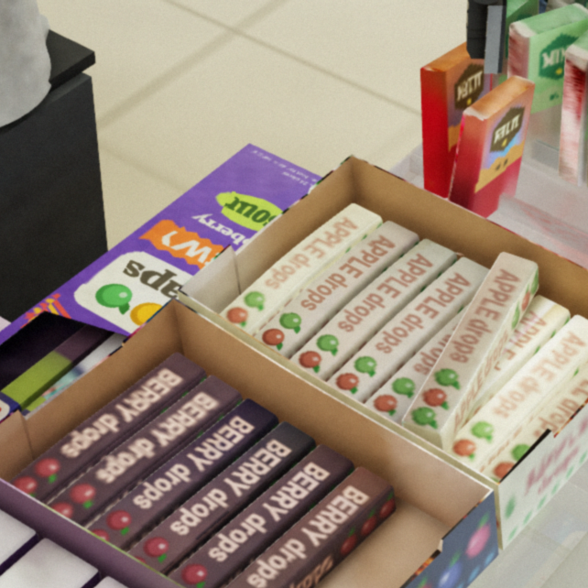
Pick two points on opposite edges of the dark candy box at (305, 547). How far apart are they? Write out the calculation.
Physical size ≈ 2.1 cm
Opposite edges: (288, 530), (329, 573)
Size in the image = √((329 − 288)² + (573 − 530)²) = 59 px
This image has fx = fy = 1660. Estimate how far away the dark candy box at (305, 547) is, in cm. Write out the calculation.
Distance from the camera = focal length × physical size / size in the image = 1660 × 2.1 / 59 = 59.1 cm
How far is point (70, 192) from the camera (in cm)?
129.3
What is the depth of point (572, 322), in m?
0.66
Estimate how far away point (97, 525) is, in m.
0.58
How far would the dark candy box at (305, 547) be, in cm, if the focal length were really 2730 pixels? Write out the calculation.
Distance from the camera = focal length × physical size / size in the image = 2730 × 2.1 / 59 = 97.2 cm
